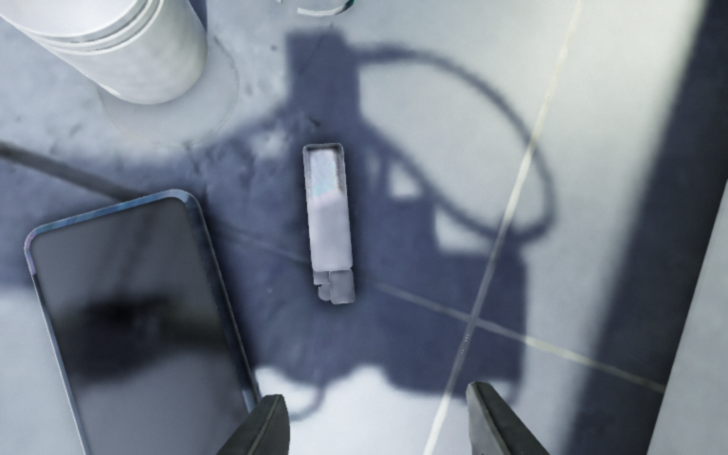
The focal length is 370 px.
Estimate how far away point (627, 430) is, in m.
0.20
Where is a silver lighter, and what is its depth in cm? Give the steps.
Location: (323, 245)
Endpoints: (322, 144), (335, 304)
Span in the image = √((335 - 322)² + (304 - 144)²) = 161 px
Real span ≈ 7.7 cm
Depth = focal length · real span / span in the image = 370 · 7.7 / 161 = 17.7 cm
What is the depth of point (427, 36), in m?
0.20
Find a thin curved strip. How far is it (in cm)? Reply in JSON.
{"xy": [350, 3], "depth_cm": 19.0}
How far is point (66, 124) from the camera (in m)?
0.18
